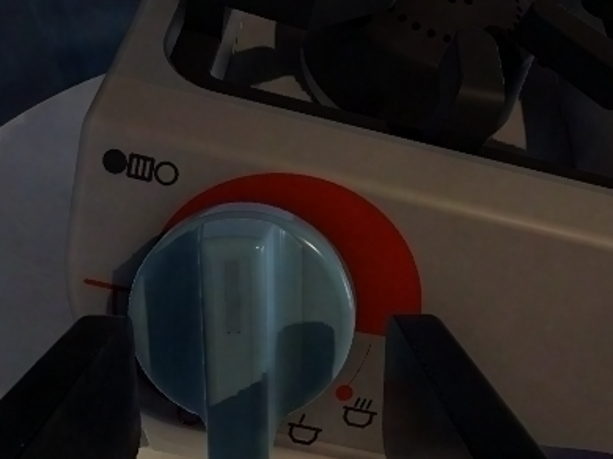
**The spot at pixel <288, 340> is how far from the camera?
A: 0.086 m
B: 0.045 m**
A

**Tell me how far it is between the spot at pixel <195, 230> and the spot at pixel <195, 269>. (in m)**
0.007 m

**What is the depth value of the spot at pixel <195, 230>?
A: 0.079 m
B: 0.124 m**
A

**Could you estimate how far the spot at pixel <19, 308> is from the camera?
A: 0.420 m
B: 0.869 m**
A

**how far is it the spot at pixel <99, 286> to the spot at pixel <129, 216>
(in m)**
0.015 m

**What's the range from the camera to the spot at pixel <99, 286>?
A: 0.042 m
B: 0.092 m**
B

**Is the spot at pixel <579, 27> nearer the camera than the spot at pixel <129, 216> is?
A: No
B: Yes**
A

